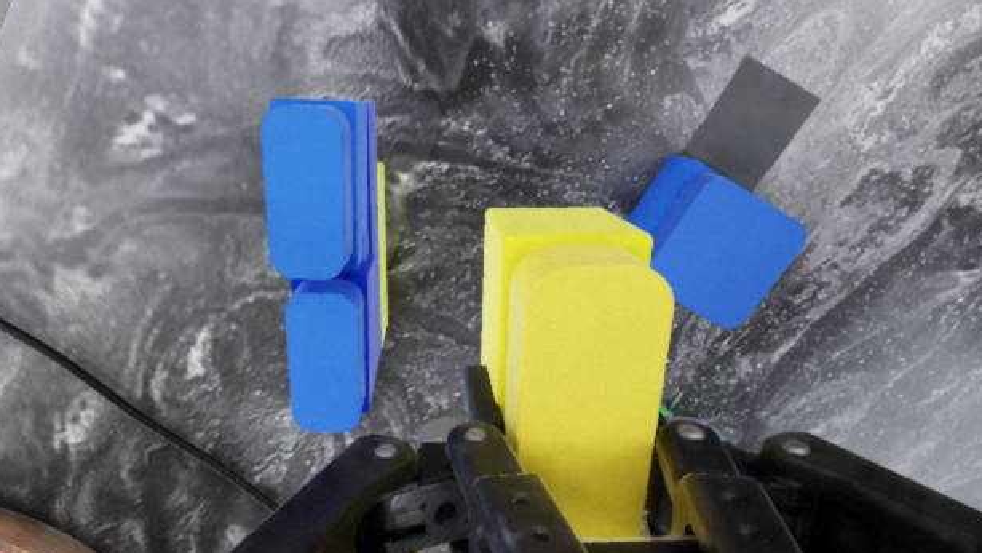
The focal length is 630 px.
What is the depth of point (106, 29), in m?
0.323
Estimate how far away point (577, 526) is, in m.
0.134
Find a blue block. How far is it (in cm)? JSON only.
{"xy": [693, 250], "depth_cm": 30.1}
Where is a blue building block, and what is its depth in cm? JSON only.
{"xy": [302, 221], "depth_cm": 22.3}
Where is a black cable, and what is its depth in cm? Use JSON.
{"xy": [43, 349], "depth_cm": 36.7}
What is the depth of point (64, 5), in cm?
31.9
